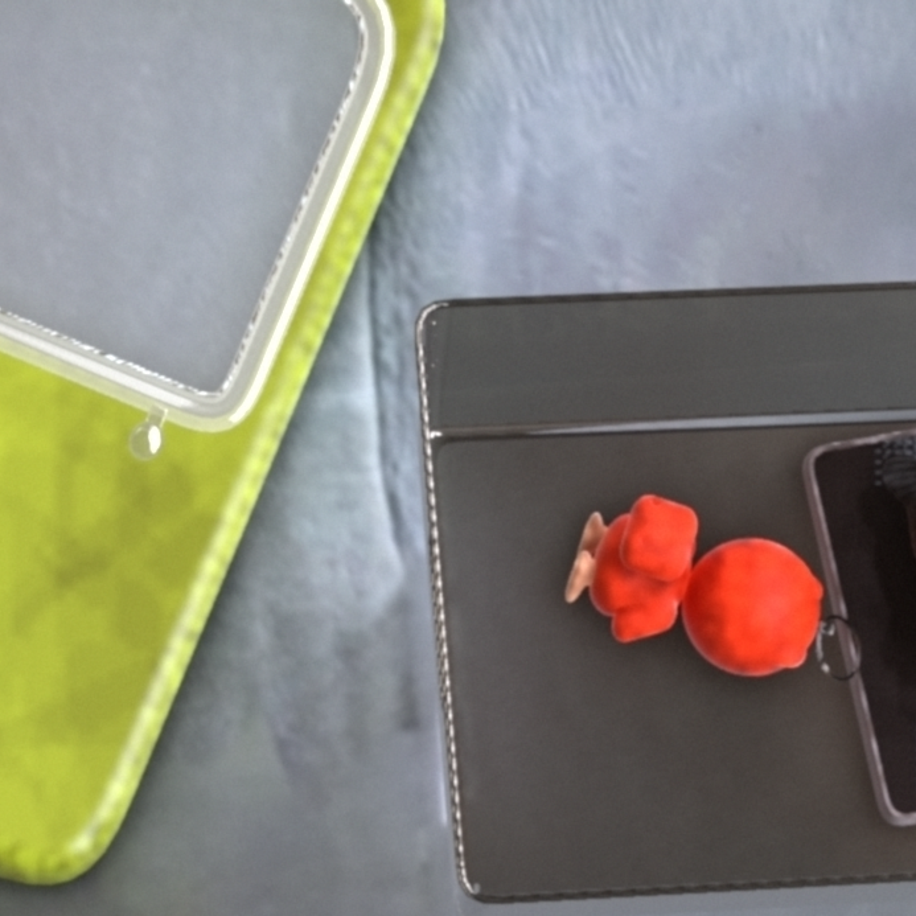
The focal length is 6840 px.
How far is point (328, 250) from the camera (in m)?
2.404
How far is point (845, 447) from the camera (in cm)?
243.3
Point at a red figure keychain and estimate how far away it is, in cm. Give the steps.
Position in the image: (730, 620)
Endpoints: (703, 656), (739, 539)
Apparent size = sqrt((739 - 703)^2 + (656 - 539)^2) = 122 px
Physical size: about 4.3 cm
Distance = focal length * physical size / apparent size = 6840 * 4.3 / 122 = 241.1 cm
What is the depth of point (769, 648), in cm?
238.3
